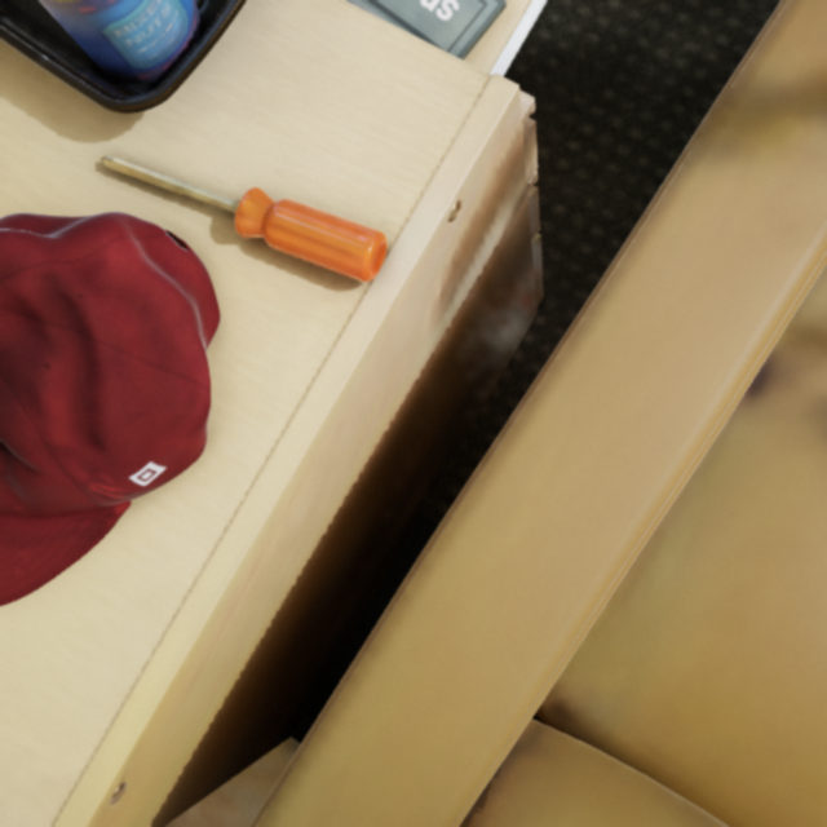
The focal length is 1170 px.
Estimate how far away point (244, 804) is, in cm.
101.7
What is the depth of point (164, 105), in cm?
71.3
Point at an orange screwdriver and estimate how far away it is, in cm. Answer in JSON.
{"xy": [332, 246], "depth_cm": 65.6}
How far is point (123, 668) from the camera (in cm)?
67.4
